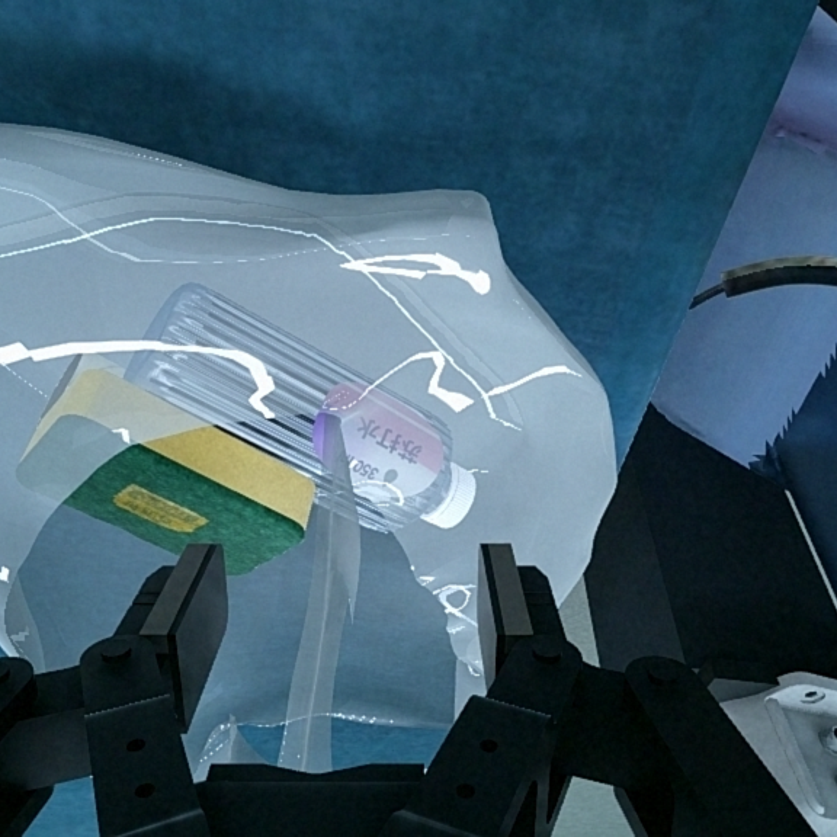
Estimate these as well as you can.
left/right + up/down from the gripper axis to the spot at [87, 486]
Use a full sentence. To center the spot at [87, 486] on the tool axis, the gripper moves 11.9 centimetres left and 4.7 centimetres down.
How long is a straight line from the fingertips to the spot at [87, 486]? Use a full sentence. The spot at [87, 486] sits 20.0 centimetres from the gripper's fingertips.
